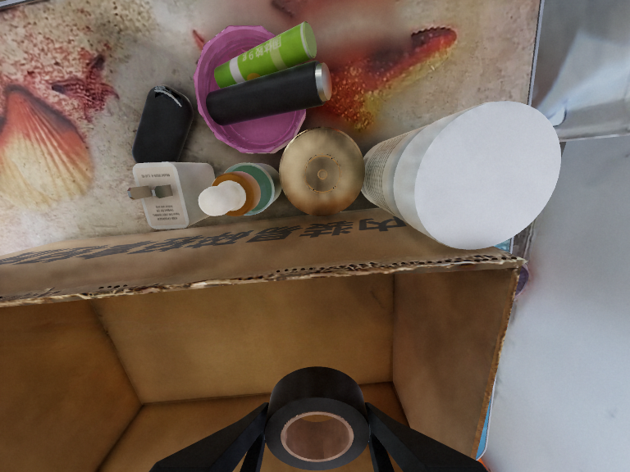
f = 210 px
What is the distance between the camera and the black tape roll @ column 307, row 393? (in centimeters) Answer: 11.0 cm
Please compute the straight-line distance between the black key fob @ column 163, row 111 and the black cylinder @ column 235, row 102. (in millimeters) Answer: 56 mm
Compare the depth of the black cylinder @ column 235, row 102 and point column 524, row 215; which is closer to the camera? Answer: Point column 524, row 215
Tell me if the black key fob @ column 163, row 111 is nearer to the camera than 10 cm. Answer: No
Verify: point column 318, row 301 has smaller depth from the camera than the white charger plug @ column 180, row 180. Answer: No
